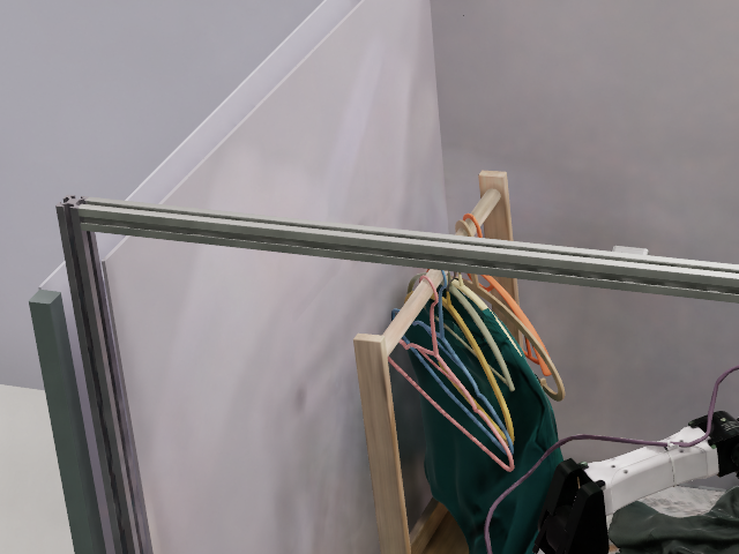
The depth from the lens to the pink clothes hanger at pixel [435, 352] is 3.4 m.
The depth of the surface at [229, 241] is 2.6 m.
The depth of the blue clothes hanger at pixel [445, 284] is 3.4 m.
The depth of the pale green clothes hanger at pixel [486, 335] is 3.4 m.
